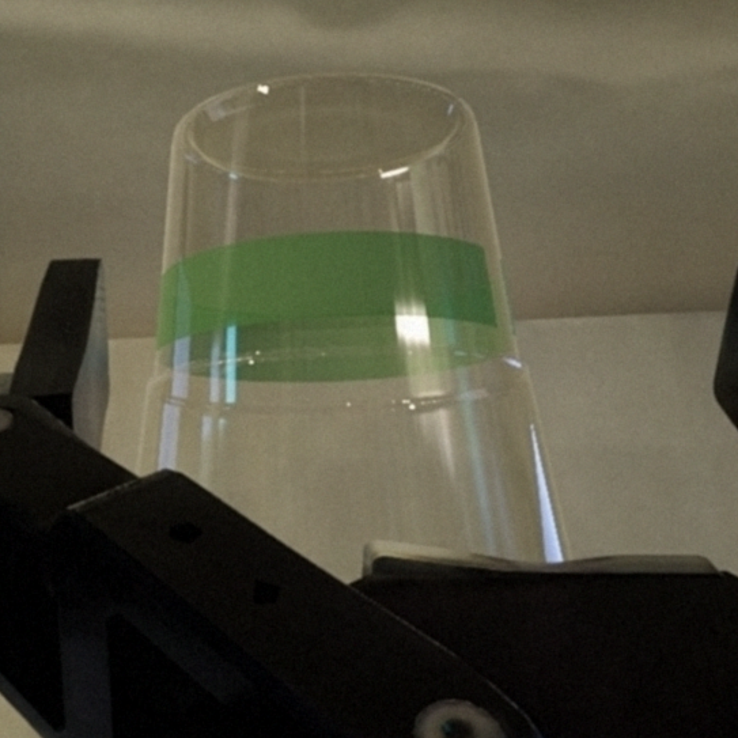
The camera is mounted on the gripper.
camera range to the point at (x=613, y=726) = 8.8 cm.
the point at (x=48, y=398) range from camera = 12.0 cm.
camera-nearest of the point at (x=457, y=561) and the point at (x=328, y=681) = The point at (x=328, y=681).
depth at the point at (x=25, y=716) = 11.3 cm.
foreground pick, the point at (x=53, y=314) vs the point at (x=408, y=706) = The point at (x=408, y=706).
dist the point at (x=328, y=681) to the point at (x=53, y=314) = 7.2 cm.
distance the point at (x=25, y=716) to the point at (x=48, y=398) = 3.1 cm.
